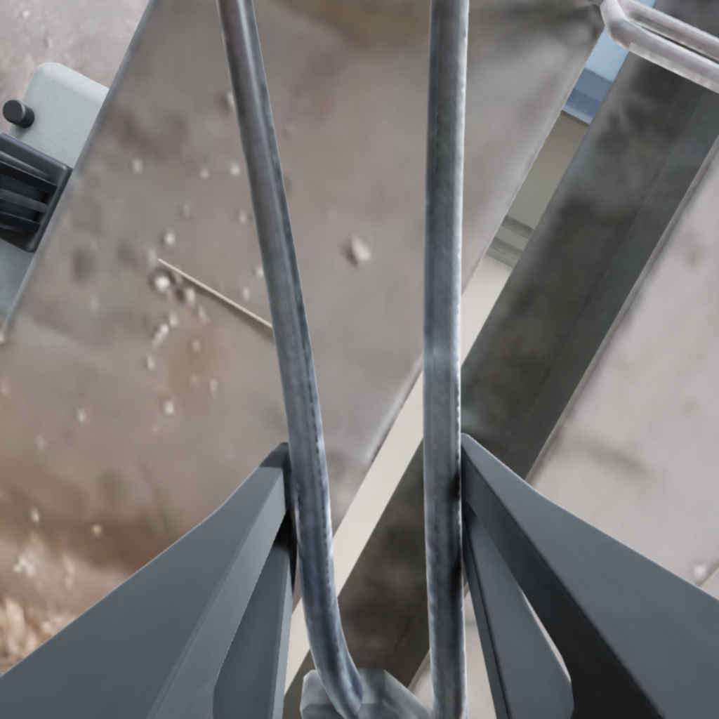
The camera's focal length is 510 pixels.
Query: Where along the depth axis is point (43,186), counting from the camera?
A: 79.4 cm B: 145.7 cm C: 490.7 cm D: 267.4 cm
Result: A
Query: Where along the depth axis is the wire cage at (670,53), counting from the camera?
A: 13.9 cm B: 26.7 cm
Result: A
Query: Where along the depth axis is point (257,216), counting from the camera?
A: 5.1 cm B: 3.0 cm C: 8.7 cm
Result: C
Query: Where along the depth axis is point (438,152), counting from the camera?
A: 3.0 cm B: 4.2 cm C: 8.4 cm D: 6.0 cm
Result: C
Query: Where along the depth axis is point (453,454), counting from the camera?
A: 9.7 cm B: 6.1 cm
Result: A
